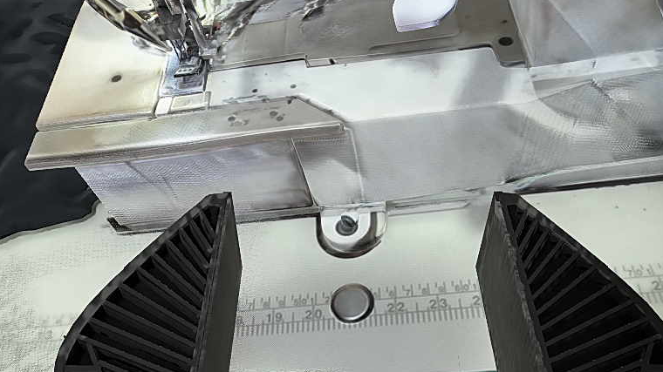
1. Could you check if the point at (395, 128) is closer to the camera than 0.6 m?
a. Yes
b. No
a
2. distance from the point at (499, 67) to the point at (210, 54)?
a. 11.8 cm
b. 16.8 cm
b
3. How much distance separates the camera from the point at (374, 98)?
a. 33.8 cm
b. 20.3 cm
a
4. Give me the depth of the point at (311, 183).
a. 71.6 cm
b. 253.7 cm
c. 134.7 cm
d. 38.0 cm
d
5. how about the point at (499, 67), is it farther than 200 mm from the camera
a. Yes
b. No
a
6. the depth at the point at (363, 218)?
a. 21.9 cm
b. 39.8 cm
b
